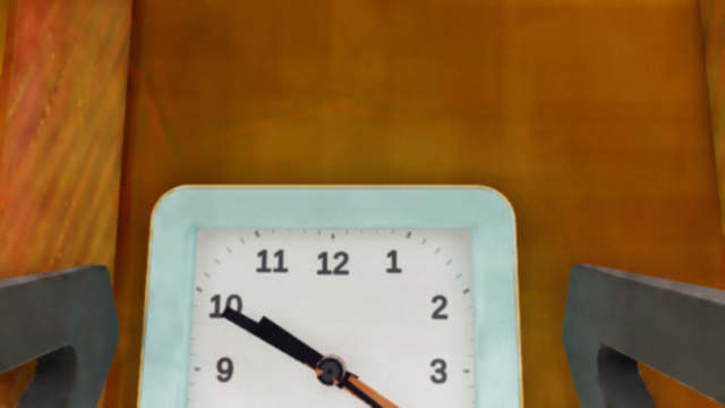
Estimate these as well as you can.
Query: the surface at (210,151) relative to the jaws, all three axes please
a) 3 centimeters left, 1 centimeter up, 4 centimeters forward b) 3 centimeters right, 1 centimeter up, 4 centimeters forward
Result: a)
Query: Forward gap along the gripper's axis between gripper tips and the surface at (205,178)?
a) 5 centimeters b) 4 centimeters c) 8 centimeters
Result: b)
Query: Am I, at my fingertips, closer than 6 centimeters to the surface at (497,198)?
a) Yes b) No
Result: a)
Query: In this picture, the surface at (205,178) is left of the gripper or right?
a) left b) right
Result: a)
